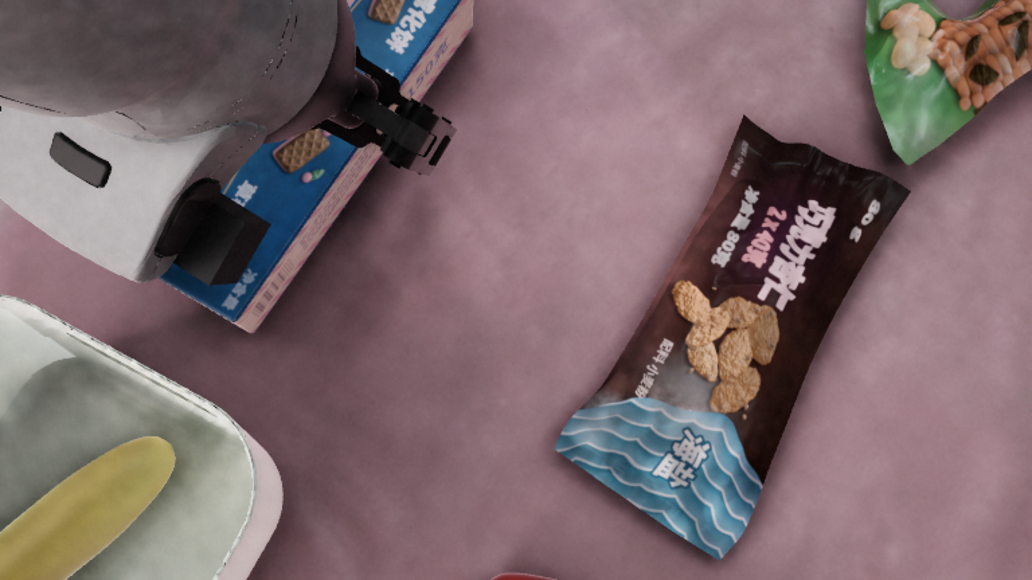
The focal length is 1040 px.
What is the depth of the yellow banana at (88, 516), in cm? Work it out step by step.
Real size ≈ 3.6 cm
Edge pixels: (61, 482), (110, 543)
Apparent size = √((110 - 61)² + (543 - 482)²) = 78 px
Depth = focal length · real size / apparent size = 1040 · 3.6 / 78 = 48.0 cm
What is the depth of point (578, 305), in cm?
54.3
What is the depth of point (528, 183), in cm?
55.7
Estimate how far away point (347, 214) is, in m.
0.55
